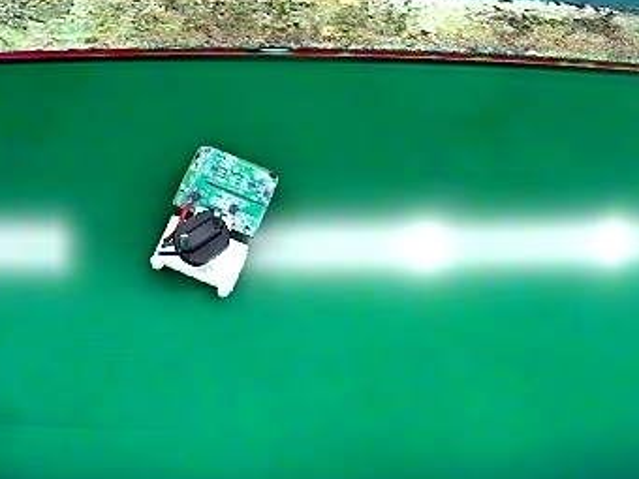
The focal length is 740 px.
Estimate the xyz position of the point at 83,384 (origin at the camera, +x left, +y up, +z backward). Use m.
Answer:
(0.123, -0.078, -0.374)

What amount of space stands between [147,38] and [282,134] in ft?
0.333

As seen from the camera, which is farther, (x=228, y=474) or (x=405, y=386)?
(x=405, y=386)

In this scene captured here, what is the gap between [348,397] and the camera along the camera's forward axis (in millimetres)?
392

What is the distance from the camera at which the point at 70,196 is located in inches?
15.75

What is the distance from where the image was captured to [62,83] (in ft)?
1.371

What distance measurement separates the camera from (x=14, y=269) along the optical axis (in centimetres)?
38.4

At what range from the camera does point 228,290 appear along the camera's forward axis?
0.381 meters

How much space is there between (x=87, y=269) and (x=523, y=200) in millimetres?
257

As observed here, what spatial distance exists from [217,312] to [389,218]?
0.111 meters

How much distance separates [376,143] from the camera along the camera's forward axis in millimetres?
434

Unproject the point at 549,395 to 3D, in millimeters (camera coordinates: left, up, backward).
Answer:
(-133, -89, -407)

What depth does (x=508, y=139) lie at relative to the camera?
1.467 feet

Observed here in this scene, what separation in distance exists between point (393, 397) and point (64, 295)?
0.610 feet

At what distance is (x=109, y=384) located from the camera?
37.6 cm

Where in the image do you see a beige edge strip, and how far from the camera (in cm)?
(196, 12), 43.7 cm
